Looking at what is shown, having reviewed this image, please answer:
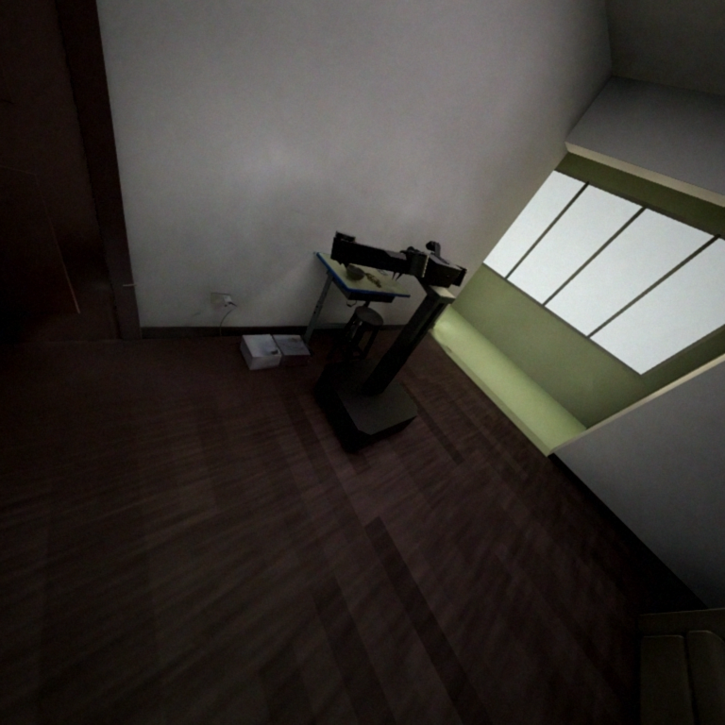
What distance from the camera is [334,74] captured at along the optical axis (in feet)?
3.820

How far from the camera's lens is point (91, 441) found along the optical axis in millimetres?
1122

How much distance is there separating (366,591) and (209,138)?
7.225 feet

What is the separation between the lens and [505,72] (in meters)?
1.574

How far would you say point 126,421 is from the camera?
1.235 m

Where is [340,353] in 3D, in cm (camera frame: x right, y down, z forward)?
(-21.3, -8.6, 237.1)

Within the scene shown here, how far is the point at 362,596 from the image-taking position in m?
1.155

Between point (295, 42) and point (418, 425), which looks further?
point (418, 425)

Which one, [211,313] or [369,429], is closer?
[369,429]

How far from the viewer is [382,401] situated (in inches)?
69.84

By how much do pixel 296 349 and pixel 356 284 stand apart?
694 millimetres

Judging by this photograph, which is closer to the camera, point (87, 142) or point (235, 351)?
point (87, 142)

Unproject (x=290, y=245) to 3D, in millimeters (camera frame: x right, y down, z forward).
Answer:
(-485, -783, 1660)

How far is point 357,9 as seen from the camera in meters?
1.056

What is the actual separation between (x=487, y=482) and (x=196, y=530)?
199.4 centimetres

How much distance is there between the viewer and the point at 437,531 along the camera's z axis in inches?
60.43

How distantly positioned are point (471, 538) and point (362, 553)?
797mm
